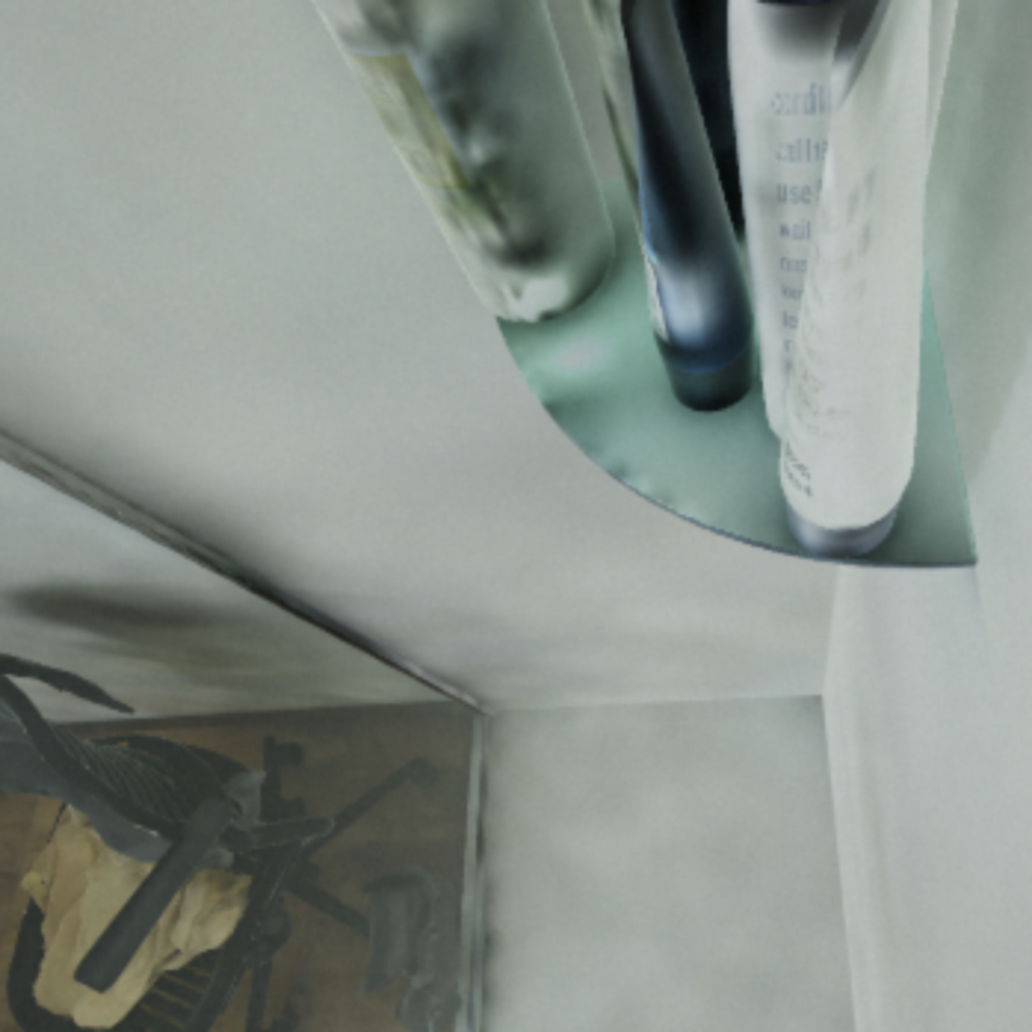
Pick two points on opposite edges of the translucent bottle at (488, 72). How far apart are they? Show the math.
Actual span ≈ 7.3 cm
Opposite edges: (384, 130), (555, 36)
Span in pixels = √((555 - 384)² + (130 - 36)²) = 195 px
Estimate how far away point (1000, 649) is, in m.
0.258
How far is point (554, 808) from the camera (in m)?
1.544
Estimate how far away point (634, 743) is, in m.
1.542
